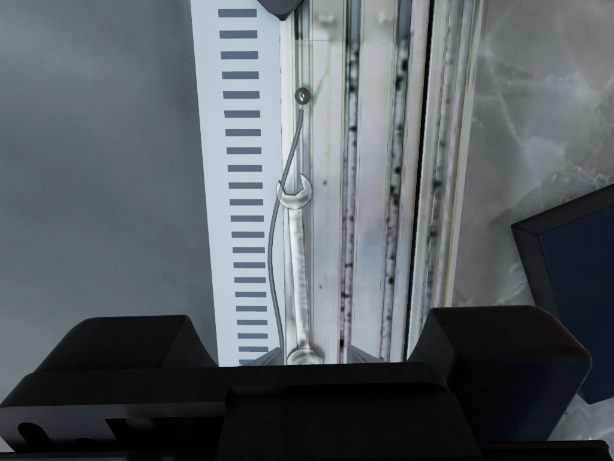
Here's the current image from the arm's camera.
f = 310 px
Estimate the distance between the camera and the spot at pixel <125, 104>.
The camera is 199 mm from the spot at pixel <125, 104>.
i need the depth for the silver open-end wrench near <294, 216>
It's about 203 mm away.
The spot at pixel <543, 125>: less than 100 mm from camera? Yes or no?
No
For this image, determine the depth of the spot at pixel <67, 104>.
It's roughly 200 mm from the lens.
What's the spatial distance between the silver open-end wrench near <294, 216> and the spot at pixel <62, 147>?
About 160 mm, straight-line.
